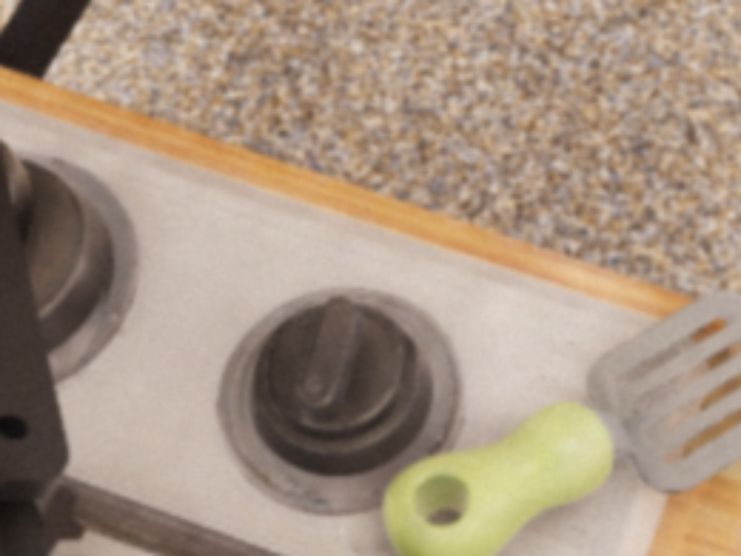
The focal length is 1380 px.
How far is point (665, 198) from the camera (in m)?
0.923
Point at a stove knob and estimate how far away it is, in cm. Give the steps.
Pixel: (317, 403)
Edge pixels: (276, 454), (403, 328)
Span in the image = √((403 − 276)² + (454 − 328)²) = 179 px
Physical span ≈ 3.5 cm
Distance = focal length × physical span ÷ span in the image = 1380 × 3.5 ÷ 179 = 27.0 cm
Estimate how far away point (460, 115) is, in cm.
94.7
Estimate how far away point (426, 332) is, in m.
0.282
